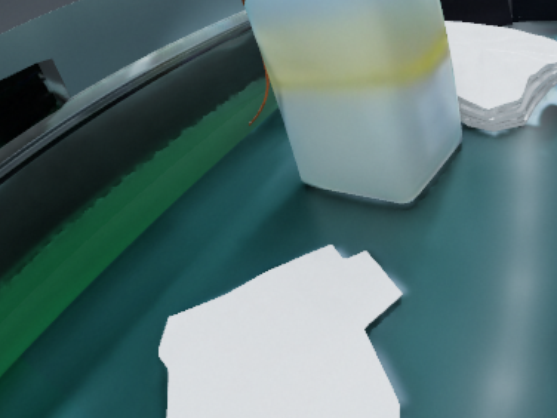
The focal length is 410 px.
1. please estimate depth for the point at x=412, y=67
Approx. 113 mm.
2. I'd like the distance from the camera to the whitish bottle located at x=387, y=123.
Approx. 114 mm.
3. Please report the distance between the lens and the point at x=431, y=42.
Approx. 120 mm.
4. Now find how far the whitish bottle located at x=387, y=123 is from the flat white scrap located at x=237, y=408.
Approx. 86 mm.
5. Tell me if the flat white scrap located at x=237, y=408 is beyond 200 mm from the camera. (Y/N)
N.
